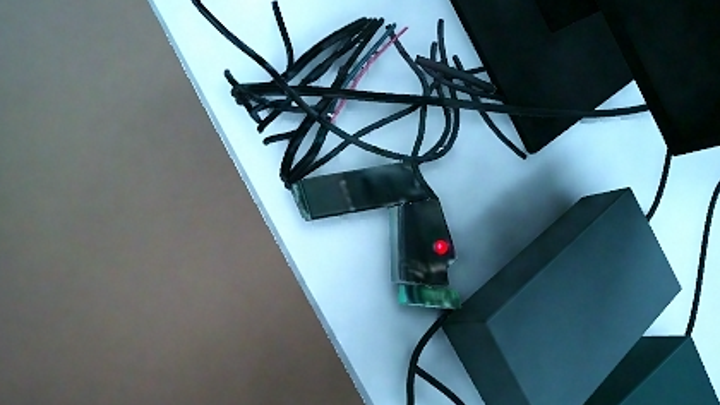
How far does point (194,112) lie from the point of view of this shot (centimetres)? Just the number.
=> 48.9
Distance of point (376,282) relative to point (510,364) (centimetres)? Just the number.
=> 11.0
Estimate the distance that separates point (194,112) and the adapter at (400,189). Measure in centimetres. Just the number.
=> 15.9
